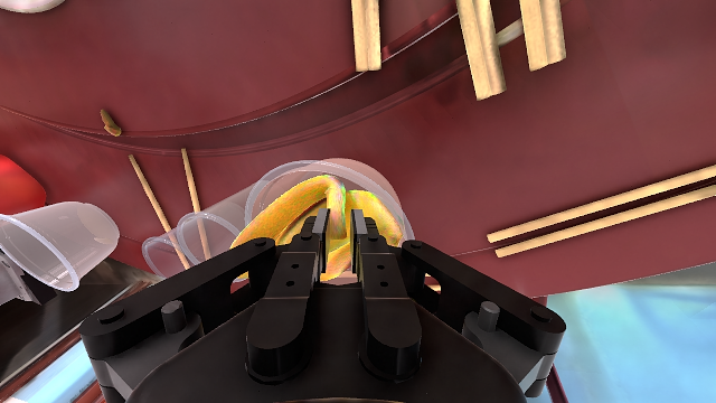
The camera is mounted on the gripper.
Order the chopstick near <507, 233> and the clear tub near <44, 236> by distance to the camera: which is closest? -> the chopstick
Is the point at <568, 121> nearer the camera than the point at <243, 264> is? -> no
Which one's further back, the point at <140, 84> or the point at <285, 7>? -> the point at <140, 84>
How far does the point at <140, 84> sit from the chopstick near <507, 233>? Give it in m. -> 0.321 meters
